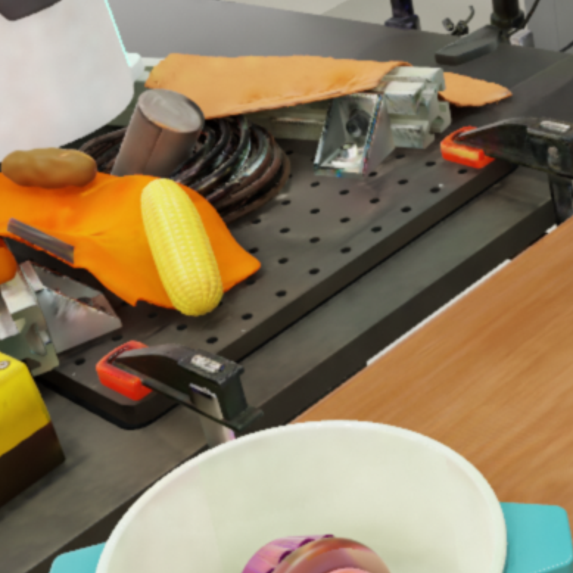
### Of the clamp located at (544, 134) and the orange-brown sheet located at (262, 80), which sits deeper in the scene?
Between the clamp located at (544, 134) and the orange-brown sheet located at (262, 80), the object deeper in the scene is the orange-brown sheet.

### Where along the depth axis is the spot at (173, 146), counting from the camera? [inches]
The spot at (173, 146) is at a depth of 31.7 inches.

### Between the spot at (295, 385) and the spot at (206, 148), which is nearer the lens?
The spot at (206, 148) and the spot at (295, 385) differ in depth, and the closer of them is the spot at (295, 385).

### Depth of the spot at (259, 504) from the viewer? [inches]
The picture puts the spot at (259, 504) at a depth of 18.4 inches.

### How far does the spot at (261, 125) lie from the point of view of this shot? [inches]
The camera's distance to the spot at (261, 125) comes out to 34.3 inches.

